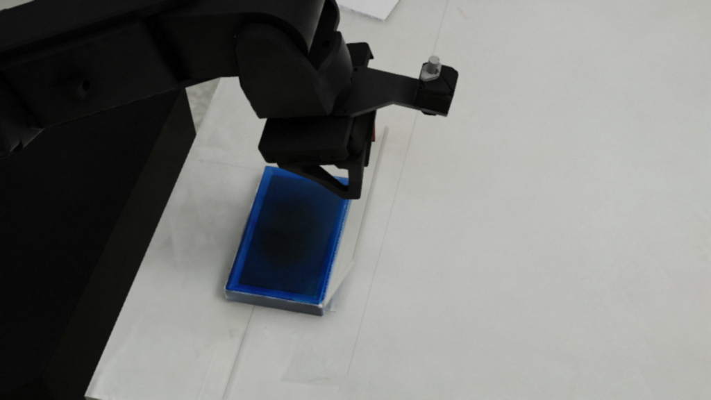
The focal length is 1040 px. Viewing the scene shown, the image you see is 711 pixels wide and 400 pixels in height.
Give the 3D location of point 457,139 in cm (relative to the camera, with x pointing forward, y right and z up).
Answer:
(97.4, 9.6, 5.7)

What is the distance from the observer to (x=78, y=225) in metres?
1.35

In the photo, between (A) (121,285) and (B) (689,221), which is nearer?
(B) (689,221)

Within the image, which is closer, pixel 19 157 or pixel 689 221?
pixel 689 221

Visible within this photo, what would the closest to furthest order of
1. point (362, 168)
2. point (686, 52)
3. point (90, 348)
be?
point (362, 168), point (686, 52), point (90, 348)

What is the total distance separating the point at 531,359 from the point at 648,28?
1.320 ft

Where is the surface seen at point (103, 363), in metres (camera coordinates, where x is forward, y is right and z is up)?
(0.845, -0.205, -0.133)

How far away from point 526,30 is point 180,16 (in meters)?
0.49

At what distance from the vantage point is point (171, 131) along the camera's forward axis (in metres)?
1.49

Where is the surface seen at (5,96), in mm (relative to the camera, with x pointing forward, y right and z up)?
(691, -232, 69)

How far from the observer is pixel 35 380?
1.22m

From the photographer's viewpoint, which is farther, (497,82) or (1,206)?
(1,206)

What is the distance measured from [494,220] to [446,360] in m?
0.15

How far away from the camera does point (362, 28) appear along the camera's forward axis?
3.496 ft

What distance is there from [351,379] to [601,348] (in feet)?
0.67

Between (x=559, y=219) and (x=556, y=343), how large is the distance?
12.4 cm

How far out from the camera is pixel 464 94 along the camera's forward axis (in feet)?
3.31

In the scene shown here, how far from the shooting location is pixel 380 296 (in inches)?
34.44

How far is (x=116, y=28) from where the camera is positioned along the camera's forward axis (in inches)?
26.52

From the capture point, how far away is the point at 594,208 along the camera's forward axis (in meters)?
0.92

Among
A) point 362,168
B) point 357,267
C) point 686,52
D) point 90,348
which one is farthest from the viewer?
point 90,348

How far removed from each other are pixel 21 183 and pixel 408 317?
734 millimetres

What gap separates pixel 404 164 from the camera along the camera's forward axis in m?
0.96
